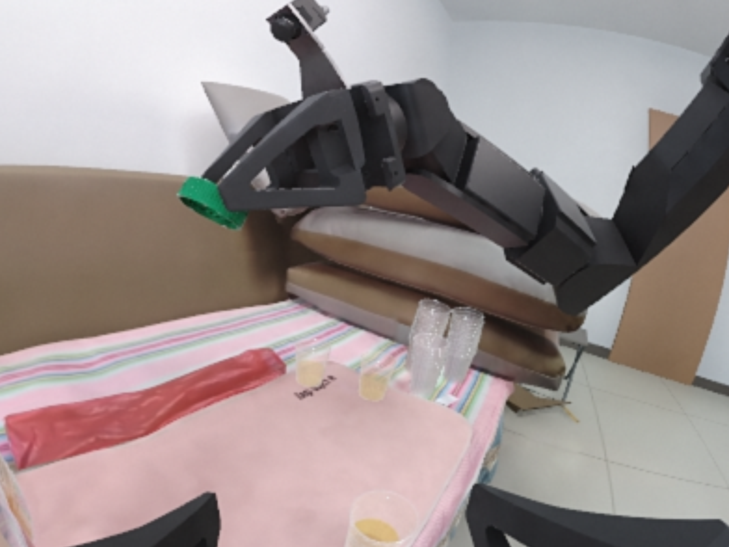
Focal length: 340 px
Q: how far away is the red plastic bag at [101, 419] from the camera in this shot
A: 380 mm
Q: Where is the clear cup at [376, 544] vertically relative to where my hand is pointing, in the wrist camera image?
A: down 169 mm
Q: distance left right from fingers to the green bottle cap at [198, 194]?
A: left 67 mm
Q: Give me the in-plane correction for aiming the gripper at the spot at [672, 205].
A: right 354 mm, up 132 mm
Q: Say whether the spot at [281, 460] is less than 200 mm from the pincer tips.
A: no
Q: For the next grasp on the spot at [454, 198], shift left or shift right?
A: right
Q: According to the camera on the gripper, do we move up or down to point at the green bottle cap at [198, 194]?
A: up
